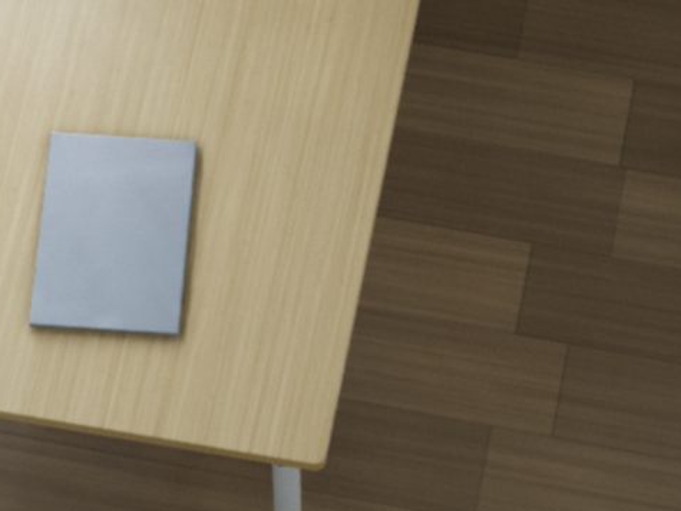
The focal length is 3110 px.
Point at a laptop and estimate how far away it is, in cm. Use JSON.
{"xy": [91, 277], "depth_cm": 444.0}
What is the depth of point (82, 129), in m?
4.545
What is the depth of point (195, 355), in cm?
440.6
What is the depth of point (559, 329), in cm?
519.7
